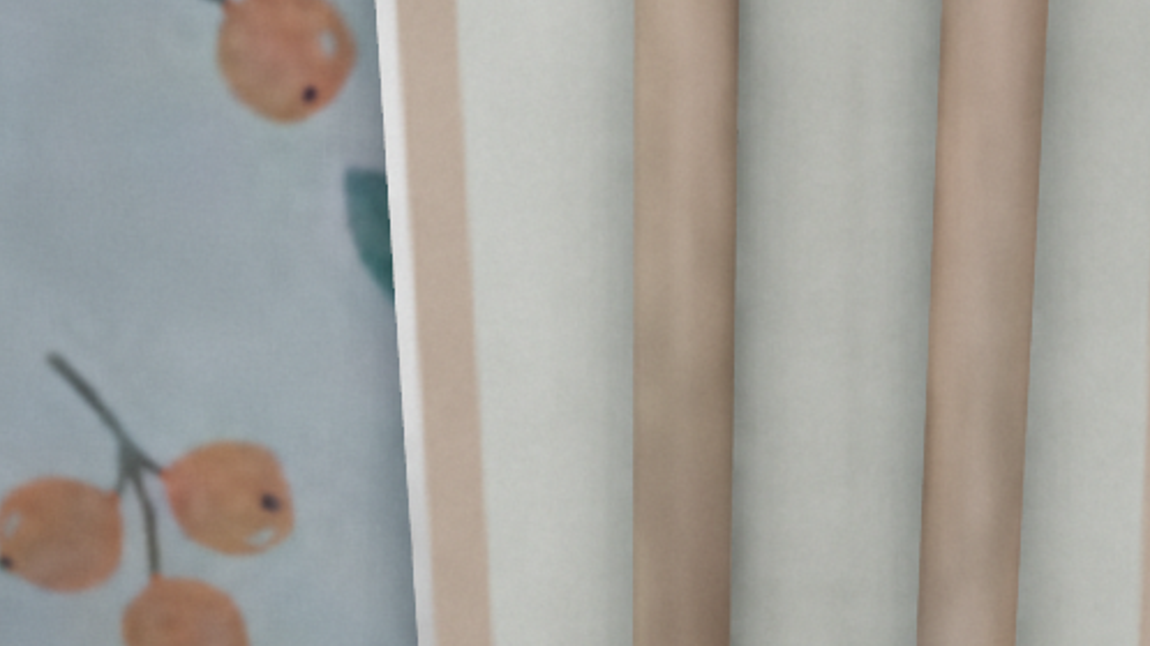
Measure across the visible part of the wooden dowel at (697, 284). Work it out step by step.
Physical size ≈ 1.6 cm
Edge pixels: (633, 284), (736, 284)
Size in pixels = 736 - 633 = 103 px
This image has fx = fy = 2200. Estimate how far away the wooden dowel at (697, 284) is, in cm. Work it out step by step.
Distance = focal length · physical size / size in pixels = 2200 · 1.6 / 103 = 34.2 cm
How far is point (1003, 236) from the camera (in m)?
0.345
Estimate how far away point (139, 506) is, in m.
0.383
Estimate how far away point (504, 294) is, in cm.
36.5
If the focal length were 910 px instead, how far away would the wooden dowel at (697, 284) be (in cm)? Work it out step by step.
Distance = focal length · physical size / size in pixels = 910 · 1.6 / 103 = 14.1 cm
